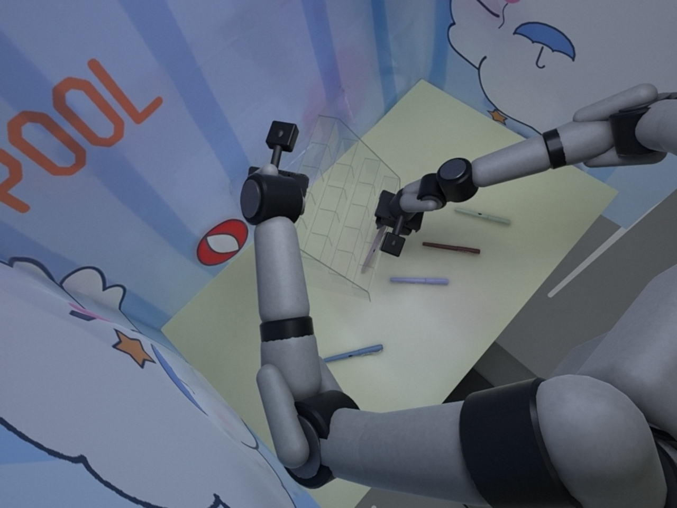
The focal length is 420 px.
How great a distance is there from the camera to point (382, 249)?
0.845 meters

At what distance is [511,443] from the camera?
28.6cm

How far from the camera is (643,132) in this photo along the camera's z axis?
0.568m

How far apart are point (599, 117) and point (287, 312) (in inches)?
21.74

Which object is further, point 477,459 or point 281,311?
point 281,311

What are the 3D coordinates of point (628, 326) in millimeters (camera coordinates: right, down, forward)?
(283, 70, 407)

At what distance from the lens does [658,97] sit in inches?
23.15

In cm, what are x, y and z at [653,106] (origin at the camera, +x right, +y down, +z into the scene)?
(42.7, -20.0, 56.6)

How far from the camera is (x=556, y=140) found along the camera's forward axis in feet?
2.178

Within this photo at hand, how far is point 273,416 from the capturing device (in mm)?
434

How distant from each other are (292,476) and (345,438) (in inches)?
3.67

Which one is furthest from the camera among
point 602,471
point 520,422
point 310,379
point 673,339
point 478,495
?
point 310,379

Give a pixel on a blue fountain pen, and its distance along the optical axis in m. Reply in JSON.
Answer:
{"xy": [337, 356], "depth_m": 0.963}

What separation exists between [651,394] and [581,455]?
4.83 inches

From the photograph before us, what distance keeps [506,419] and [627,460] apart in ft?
0.232

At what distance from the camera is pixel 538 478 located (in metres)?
0.274

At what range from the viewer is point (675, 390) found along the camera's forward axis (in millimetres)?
328

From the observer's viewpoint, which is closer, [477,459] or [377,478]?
[477,459]
